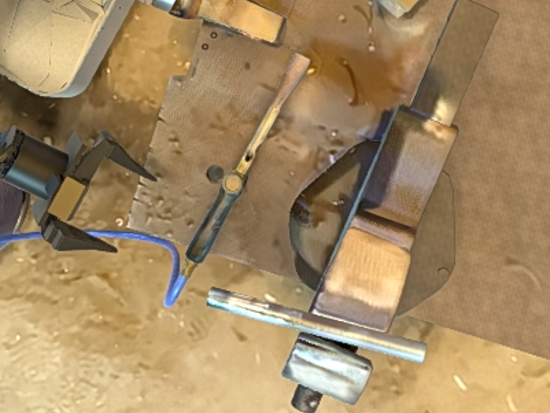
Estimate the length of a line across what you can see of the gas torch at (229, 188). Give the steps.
True size ≈ 31.5 cm
Edge pixels: (183, 277), (301, 55)
Size in the image = √((301 − 183)² + (277 − 55)²) = 251 px
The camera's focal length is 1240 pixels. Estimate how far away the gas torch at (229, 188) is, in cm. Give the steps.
Distance from the camera = focal length × true size / size in the image = 1240 × 31.5 / 251 = 155.6 cm
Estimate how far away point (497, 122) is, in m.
1.574
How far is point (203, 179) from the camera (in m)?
1.581
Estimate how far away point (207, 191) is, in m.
1.582
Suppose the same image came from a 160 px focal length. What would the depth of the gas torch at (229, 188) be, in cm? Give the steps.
Distance from the camera = focal length × true size / size in the image = 160 × 31.5 / 251 = 20.1 cm
